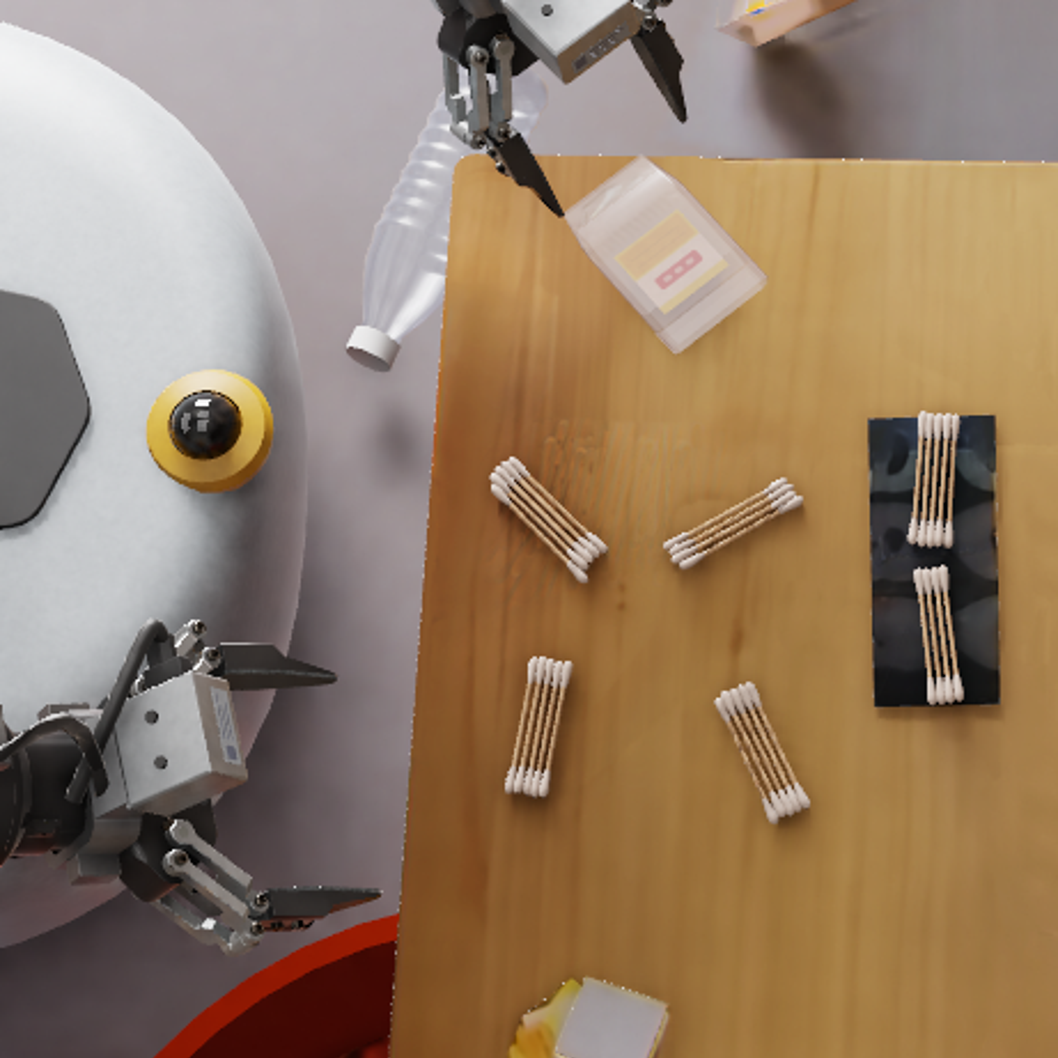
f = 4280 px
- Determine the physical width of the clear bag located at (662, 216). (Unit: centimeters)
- 6 cm
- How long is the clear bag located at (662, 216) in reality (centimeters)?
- 9 cm
